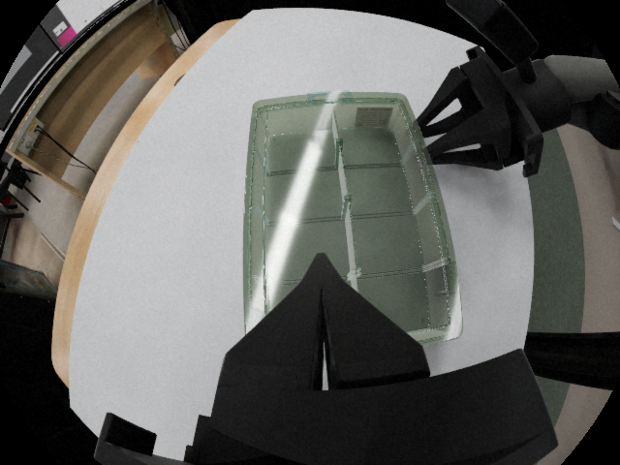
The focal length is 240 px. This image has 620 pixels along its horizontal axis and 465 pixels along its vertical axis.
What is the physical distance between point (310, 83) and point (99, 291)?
0.346 m

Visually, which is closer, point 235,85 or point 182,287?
point 182,287

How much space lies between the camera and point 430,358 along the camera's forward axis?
6.01 inches

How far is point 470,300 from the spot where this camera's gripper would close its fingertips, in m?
0.146

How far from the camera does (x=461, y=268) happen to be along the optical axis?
172 millimetres

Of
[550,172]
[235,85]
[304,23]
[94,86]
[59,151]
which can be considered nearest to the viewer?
[235,85]

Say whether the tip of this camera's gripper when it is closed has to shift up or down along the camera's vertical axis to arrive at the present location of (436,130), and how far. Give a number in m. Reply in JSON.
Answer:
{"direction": "up", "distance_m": 0.108}

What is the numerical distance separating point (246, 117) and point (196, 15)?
1.345 m

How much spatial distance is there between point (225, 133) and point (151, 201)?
0.109 meters

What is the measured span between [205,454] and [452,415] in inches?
3.18

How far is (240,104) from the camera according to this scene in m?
0.240

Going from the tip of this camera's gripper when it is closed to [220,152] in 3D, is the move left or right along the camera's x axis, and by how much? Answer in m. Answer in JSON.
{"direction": "left", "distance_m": 0.097}

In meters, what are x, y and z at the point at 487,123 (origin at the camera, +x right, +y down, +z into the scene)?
(0.116, -0.071, 0.112)

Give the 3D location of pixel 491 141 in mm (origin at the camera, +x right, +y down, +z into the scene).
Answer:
(125, -62, 119)

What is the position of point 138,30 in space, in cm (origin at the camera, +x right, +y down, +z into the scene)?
(-107.0, -125.7, 78.8)

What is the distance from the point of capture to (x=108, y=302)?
181 millimetres

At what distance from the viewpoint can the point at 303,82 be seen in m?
0.244

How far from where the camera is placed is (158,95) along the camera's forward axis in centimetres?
30.0

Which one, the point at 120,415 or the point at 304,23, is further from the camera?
the point at 304,23

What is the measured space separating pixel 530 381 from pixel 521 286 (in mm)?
210

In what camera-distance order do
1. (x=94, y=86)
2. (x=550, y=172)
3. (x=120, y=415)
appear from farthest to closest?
1. (x=550, y=172)
2. (x=94, y=86)
3. (x=120, y=415)

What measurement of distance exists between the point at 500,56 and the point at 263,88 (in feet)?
4.906

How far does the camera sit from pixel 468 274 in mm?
170

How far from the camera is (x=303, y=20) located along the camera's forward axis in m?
0.305

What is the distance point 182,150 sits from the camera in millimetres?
226

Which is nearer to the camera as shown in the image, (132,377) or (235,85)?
(132,377)

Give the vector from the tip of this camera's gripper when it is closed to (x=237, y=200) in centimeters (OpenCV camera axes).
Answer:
(-7.0, -4.4, 8.6)
